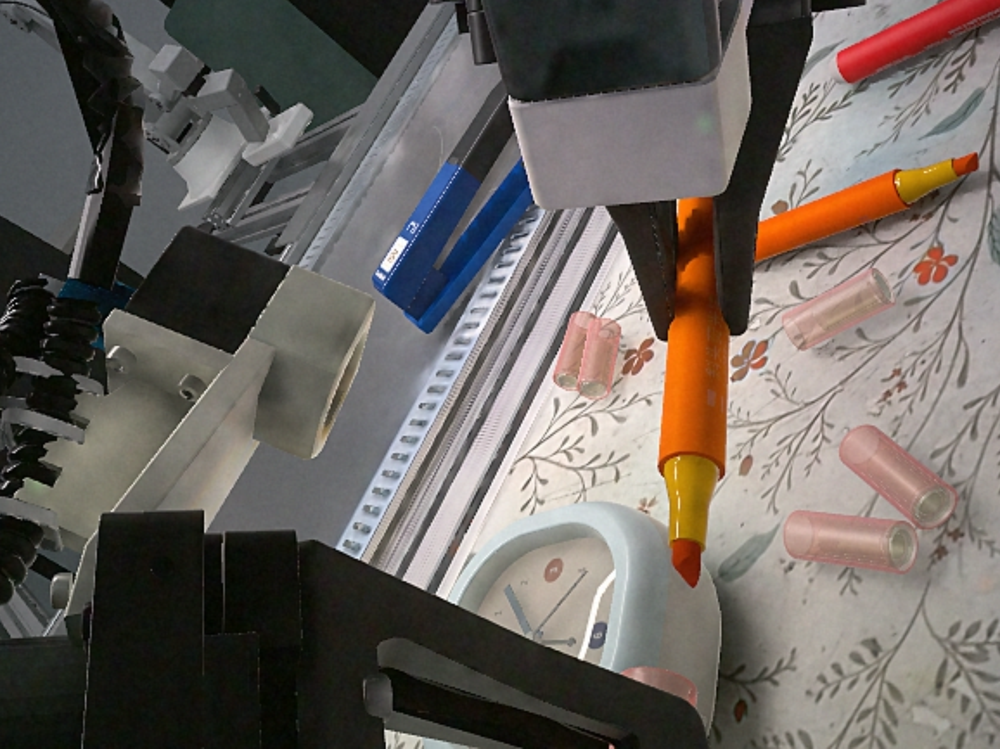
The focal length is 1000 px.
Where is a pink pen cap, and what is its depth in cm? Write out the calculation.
Location: (601, 341)
Edges: (591, 399), (607, 318)
Span in pixels = sqrt((607 - 591)^2 + (399 - 318)^2) = 83 px
Real span: about 3.8 cm
Depth = focal length * real span / span in pixels = 1000 * 3.8 / 83 = 45.8 cm
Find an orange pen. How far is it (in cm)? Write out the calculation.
Location: (708, 345)
Edges: (664, 390), (728, 392)
Span in pixels = sqrt((728 - 664)^2 + (392 - 390)^2) = 64 px
Real span: about 1.4 cm
Depth = focal length * real span / span in pixels = 1000 * 1.4 / 64 = 21.9 cm
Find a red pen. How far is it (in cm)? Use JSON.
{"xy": [978, 9], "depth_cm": 38.0}
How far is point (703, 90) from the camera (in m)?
0.14
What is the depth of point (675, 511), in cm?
21.3
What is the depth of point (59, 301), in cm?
19.7
